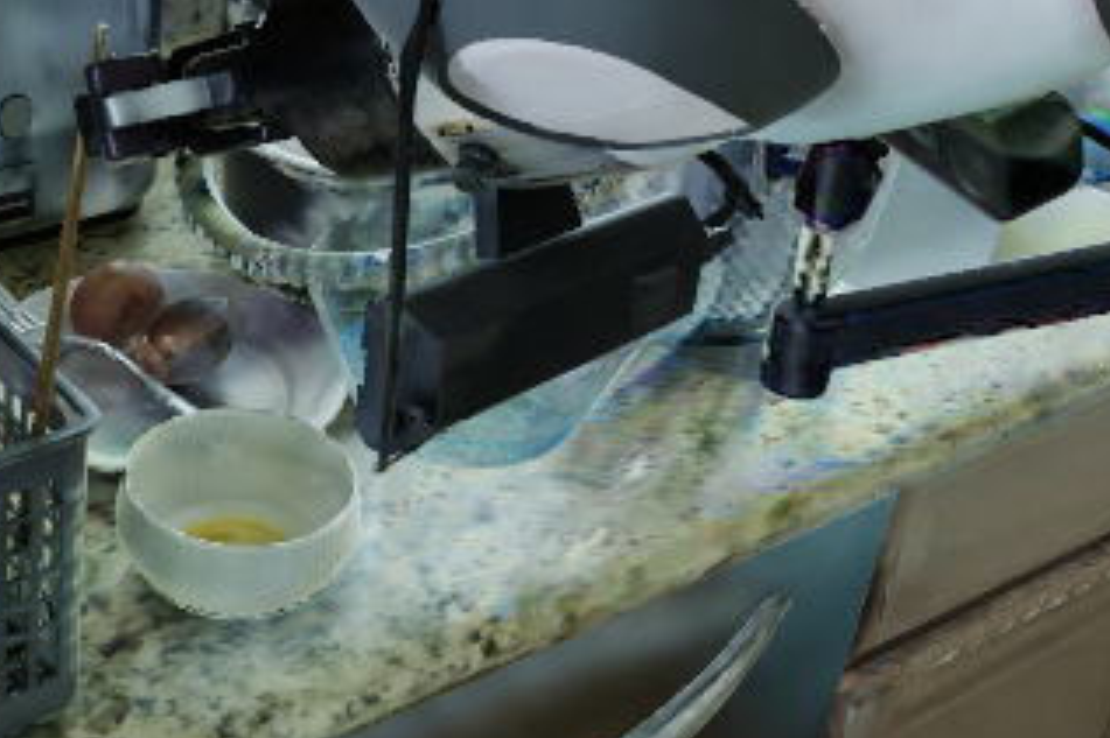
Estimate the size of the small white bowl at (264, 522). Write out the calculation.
Physical size ~ 10.6 cm
Edge pixels: (115, 514), (359, 514)
Apparent size = 359 - 115 = 244 px
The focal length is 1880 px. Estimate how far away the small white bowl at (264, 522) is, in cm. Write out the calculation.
Depth = focal length * physical size / apparent size = 1880 * 10.6 / 244 = 81.7 cm
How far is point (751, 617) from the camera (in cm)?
103.9
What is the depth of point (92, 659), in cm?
79.9
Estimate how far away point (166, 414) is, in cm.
94.8
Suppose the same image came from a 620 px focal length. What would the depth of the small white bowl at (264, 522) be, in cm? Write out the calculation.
Depth = focal length * physical size / apparent size = 620 * 10.6 / 244 = 26.9 cm
